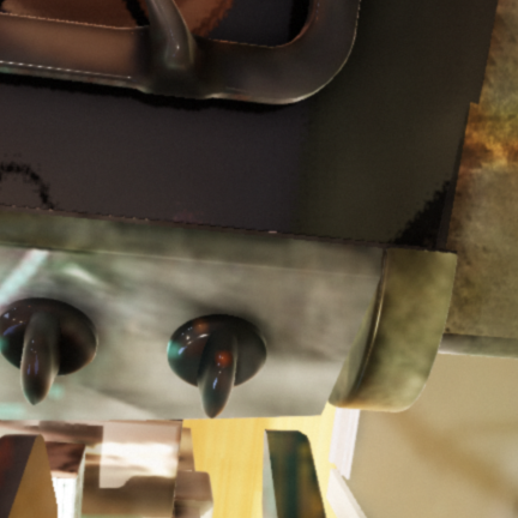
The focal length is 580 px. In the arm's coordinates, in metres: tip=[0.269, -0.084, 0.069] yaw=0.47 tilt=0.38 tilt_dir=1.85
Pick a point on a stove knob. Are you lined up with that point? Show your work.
Stove knob: at (222, 363)
Spot straight below the gripper: (160, 290)
Offset right in the image ≈ 0.025 m
Offset up in the image ≈ -0.028 m
Image right, in the arm's axes = (cos(yaw), sin(yaw)) = (cos(0.47), sin(0.47)) = (0.892, 0.453)
Image up, in the arm's axes = (-sin(yaw), cos(yaw)) = (-0.453, 0.892)
Move = offset right * image right + offset up * image up = 0.025 * (0.892, 0.453) + (-0.028) * (-0.453, 0.892) = (0.035, -0.014) m
Goal = tip + move = (0.269, -0.084) + (0.035, -0.014) = (0.304, -0.098) m
Distance to move = sqrt(0.035^2 + (-0.014)^2) = 0.038 m
Lined up (within 0.02 m)? 0.038 >= 0.02, so no
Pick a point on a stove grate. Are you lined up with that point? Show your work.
Stove grate: at (327, 43)
Spot straight below the gripper: (160, 290)
Offset right in the image ≈ 0.060 m
Offset up in the image ≈ 0.093 m
Image right, in the arm's axes = (cos(yaw), sin(yaw)) = (cos(0.47), sin(0.47)) = (0.892, 0.453)
Image up, in the arm's axes = (-sin(yaw), cos(yaw)) = (-0.453, 0.892)
Move = offset right * image right + offset up * image up = 0.060 * (0.892, 0.453) + 0.093 * (-0.453, 0.892) = (0.011, 0.110) m
Goal = tip + move = (0.269, -0.084) + (0.011, 0.110) = (0.280, 0.026) m
Distance to move = sqrt(0.011^2 + 0.110^2) = 0.111 m
Lined up (within 0.02 m)? 0.111 >= 0.02, so no
